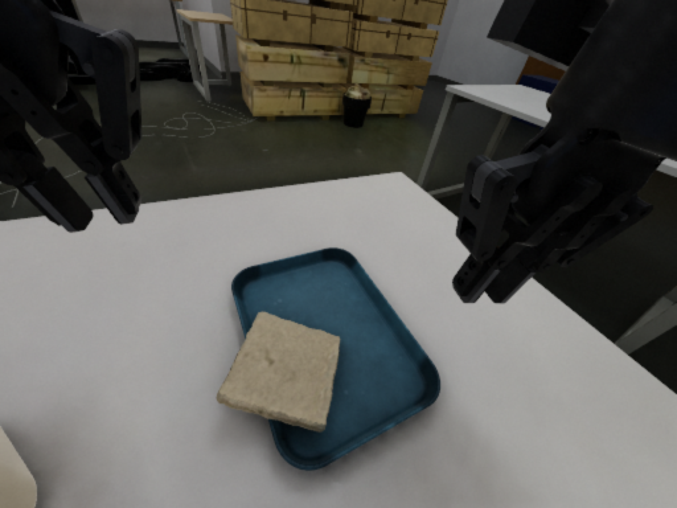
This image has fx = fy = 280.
Query: How far into the scene is the point at [542, 281], counting from the camera? [millimetres]
Result: 1596 millimetres.
Query: Give an estimate of the distance between the point at [640, 85] and the point at [410, 396]. [millimetres]
Result: 274 millimetres.
Query: Is the point at [631, 169] out past 70 millimetres from the camera? True or false?
Result: True.
Query: Taking depth into account, what's the distance between the point at [185, 187] and the point at [542, 281]? [millimetres]
Result: 2281 millimetres.
Query: Where along the depth axis is the point at [410, 396], counting from the camera? [millimetres]
Result: 281 millimetres.
Query: By what amount is the point at [185, 187] deeper than the point at [25, 93]? [millimetres]
Result: 1748 millimetres.
